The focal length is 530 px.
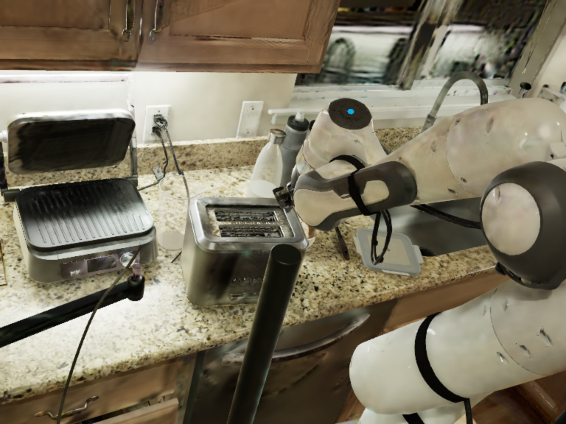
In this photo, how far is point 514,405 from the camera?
7.877 ft

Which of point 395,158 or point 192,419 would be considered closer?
point 395,158

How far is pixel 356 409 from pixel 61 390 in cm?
117.2

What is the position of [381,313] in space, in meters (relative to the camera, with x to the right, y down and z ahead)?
(0.283, 0.291, 1.534)

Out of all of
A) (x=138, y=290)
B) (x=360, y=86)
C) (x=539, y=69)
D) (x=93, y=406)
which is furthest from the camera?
(x=539, y=69)

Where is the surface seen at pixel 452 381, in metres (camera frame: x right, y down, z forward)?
(0.206, 0.207, 0.652)

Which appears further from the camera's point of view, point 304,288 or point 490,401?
point 490,401

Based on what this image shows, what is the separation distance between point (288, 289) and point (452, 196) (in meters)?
0.292

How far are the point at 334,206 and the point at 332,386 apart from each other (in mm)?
1083

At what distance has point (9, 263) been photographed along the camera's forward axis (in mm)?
1214

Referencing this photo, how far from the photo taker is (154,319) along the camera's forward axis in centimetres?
118.4

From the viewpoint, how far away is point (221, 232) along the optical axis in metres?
1.213

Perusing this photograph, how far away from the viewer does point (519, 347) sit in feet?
1.841

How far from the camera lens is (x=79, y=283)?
121.5 cm

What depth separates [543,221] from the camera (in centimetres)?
46.5

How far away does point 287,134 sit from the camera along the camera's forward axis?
1.580m

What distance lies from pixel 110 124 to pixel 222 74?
39.1 cm

